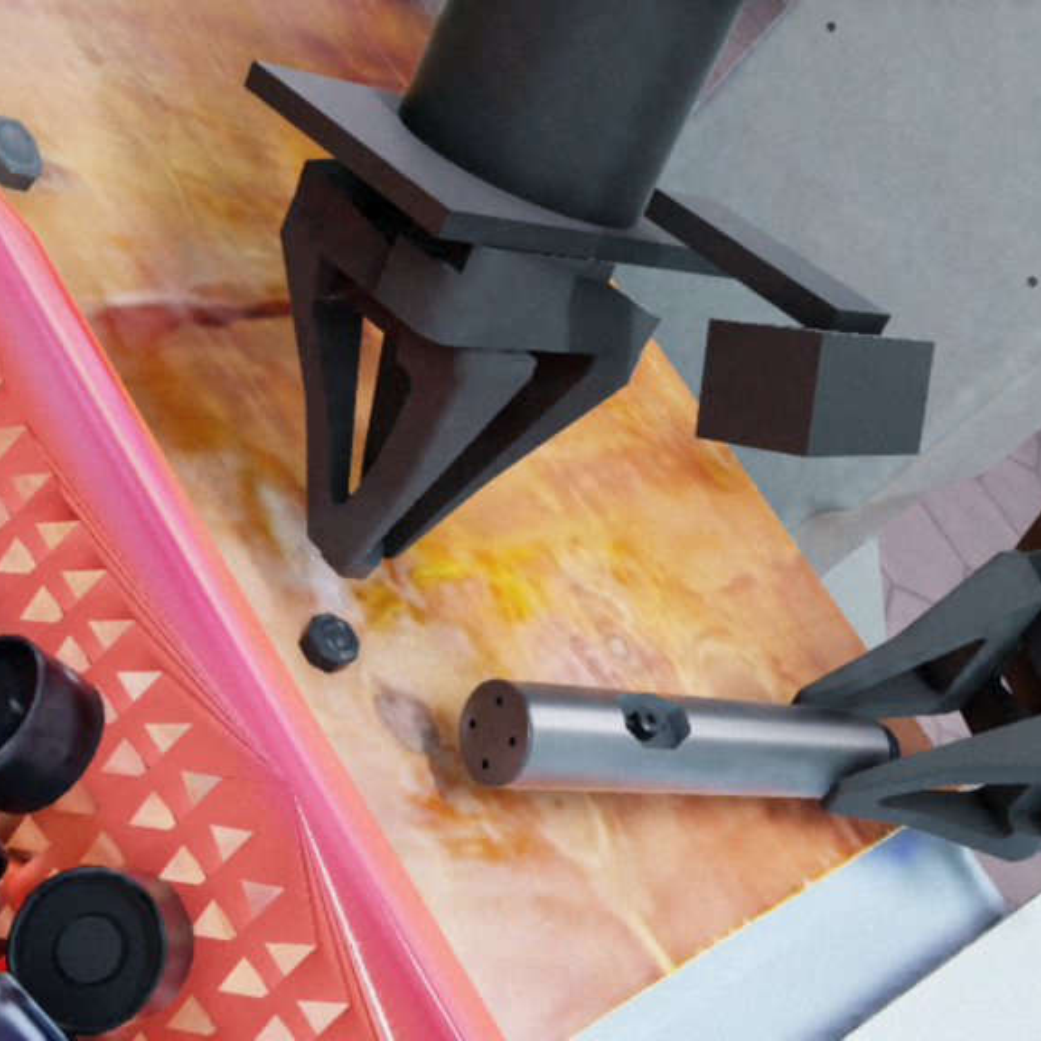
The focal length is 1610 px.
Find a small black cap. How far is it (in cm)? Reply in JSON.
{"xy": [328, 633], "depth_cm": 39.6}
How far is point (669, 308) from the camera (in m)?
0.724
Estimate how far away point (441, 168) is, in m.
0.316
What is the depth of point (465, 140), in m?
0.322
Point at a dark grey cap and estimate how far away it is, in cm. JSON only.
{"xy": [9, 161], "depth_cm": 42.9}
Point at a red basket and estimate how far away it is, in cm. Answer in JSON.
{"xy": [402, 964], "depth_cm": 24.6}
